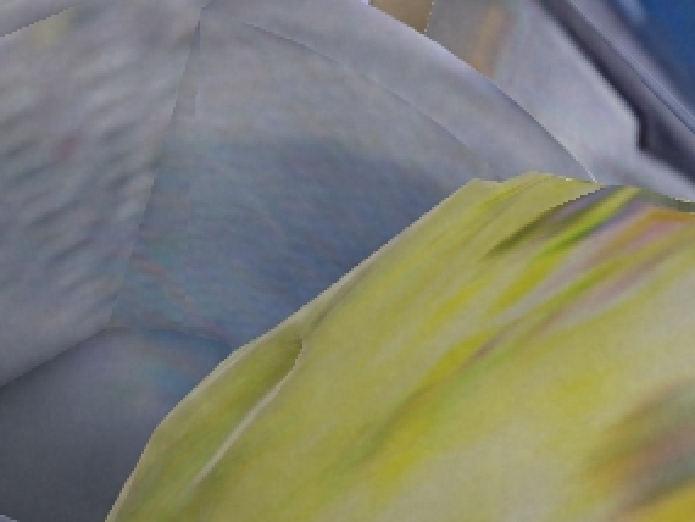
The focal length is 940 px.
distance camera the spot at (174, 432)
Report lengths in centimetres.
9 cm.
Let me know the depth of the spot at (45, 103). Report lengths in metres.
0.25 m.
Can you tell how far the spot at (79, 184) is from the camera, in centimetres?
28 cm.
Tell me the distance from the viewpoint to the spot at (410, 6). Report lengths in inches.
24 in.
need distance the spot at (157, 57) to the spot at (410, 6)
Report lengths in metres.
0.38 m.
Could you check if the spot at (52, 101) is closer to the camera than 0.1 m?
Nope.
